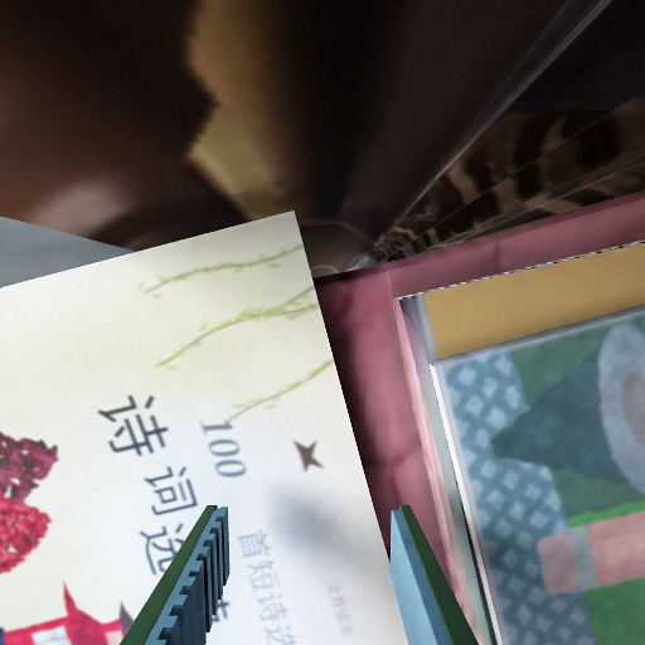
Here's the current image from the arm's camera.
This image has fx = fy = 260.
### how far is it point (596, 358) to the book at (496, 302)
Close to 0.03 m.

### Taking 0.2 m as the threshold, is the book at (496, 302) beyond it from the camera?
no

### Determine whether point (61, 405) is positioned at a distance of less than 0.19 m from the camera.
yes

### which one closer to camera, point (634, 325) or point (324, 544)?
Point (634, 325), I think.

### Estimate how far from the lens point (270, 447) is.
I'd estimate 0.11 m.

